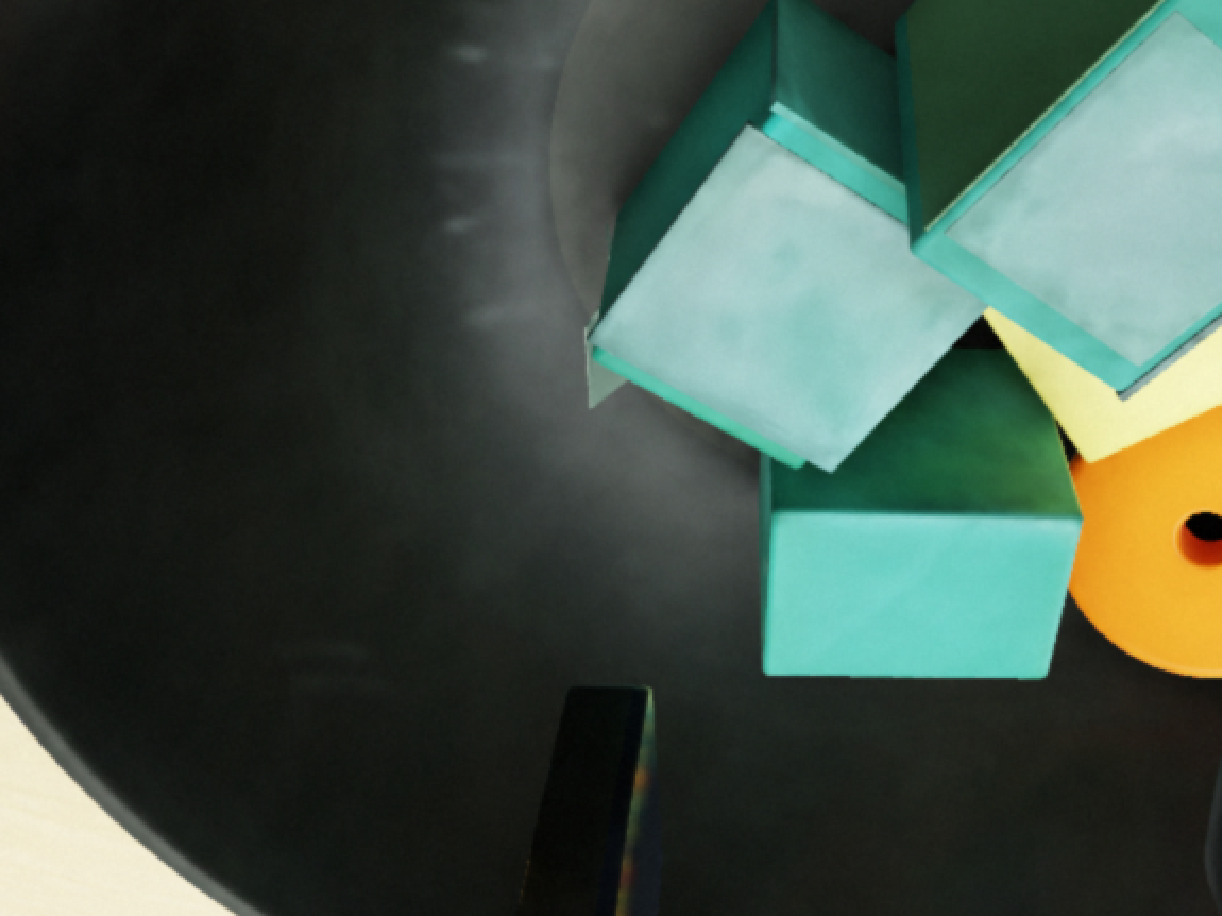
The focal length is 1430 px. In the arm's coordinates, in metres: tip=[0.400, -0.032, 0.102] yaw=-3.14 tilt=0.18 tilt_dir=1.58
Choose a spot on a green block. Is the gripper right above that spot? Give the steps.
Green block: pixel (1125, 24)
Spot straight below the gripper: (916, 521)
Gap right in the picture: about 0.012 m
Gap up in the picture: about 0.057 m
Picture right, in the arm's axes = (cos(yaw), sin(yaw)) = (cos(-3.14), sin(-3.14)) = (-1.000, -0.002)
Picture up, in the arm's axes = (-sin(yaw), cos(yaw)) = (0.002, -1.000)
Move = gap right * picture right + gap up * picture up = 0.012 * (-1.000, -0.002) + 0.057 * (0.002, -1.000) = (-0.012, -0.057) m
Target = tip + move = (0.400, -0.032) + (-0.012, -0.057) = (0.388, -0.089) m
Distance to move = sqrt((-0.012)^2 + (-0.057)^2) = 0.058 m
Lined up (within 0.02 m)? 0.058 >= 0.02, so no
